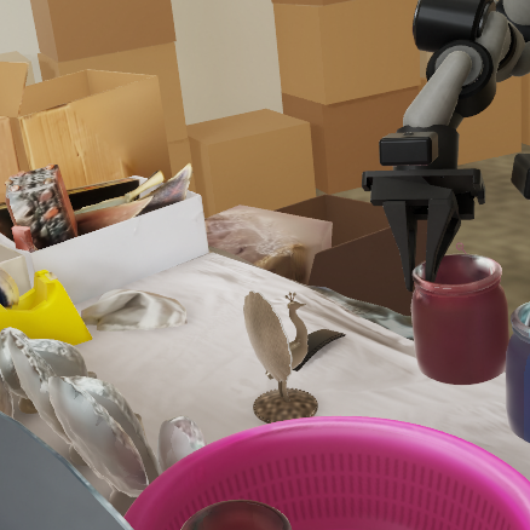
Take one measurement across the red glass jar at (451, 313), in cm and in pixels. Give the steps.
Real size ~ 8.1 cm
Edge pixels: (411, 316), (507, 311)
Size in pixels = sqrt((507 - 411)**2 + (316 - 311)**2) = 96 px
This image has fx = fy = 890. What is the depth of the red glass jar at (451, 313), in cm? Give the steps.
Depth = focal length * real size / size in pixels = 890 * 8.1 / 96 = 75.1 cm
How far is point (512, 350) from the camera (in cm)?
68.3
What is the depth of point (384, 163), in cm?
71.9
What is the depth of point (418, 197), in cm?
77.1
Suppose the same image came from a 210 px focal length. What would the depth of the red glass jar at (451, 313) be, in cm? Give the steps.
Depth = focal length * real size / size in pixels = 210 * 8.1 / 96 = 17.7 cm
